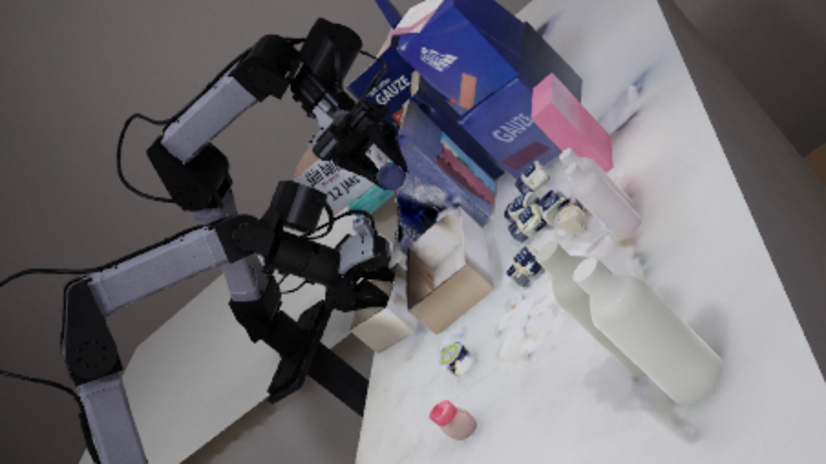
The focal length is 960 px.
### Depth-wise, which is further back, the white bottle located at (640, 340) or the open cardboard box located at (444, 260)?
open cardboard box

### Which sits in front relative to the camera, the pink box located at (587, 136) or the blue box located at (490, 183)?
pink box

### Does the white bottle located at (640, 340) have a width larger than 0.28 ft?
nope

